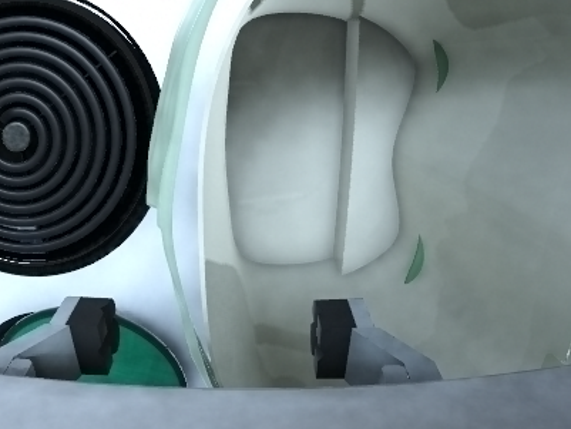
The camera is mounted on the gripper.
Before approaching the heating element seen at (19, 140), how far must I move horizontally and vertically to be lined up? 17.0cm to the left; 0.9cm up
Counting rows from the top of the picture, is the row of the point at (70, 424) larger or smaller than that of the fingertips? larger
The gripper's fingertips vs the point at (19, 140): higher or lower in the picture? lower
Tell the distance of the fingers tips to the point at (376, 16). 25.3cm
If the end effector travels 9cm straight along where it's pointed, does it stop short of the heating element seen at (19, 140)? yes
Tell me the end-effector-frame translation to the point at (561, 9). 14.7cm to the right; 10.5cm up; 6.7cm forward
